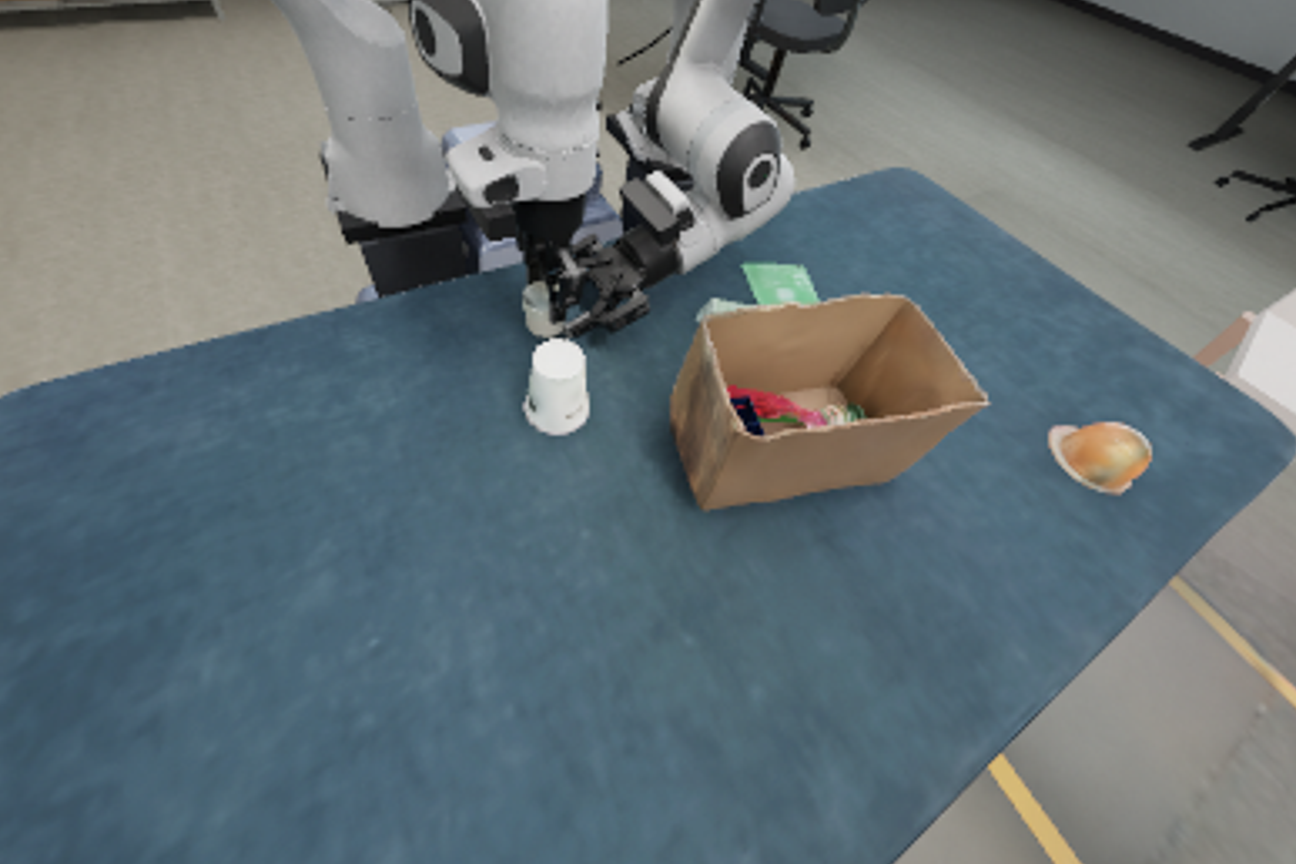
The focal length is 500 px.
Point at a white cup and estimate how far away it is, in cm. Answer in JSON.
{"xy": [554, 380], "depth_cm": 49.3}
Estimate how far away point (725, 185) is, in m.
0.547
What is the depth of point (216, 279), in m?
1.629
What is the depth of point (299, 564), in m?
0.446
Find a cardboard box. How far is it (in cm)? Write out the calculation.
Pixel: (805, 339)
Opposite edges: (810, 304), (841, 488)
Apparent size = √((841 - 810)² + (488 - 304)²) = 187 px
True size ≈ 19.4 cm
Distance from the camera = focal length · true size / apparent size = 500 · 19.4 / 187 = 51.9 cm
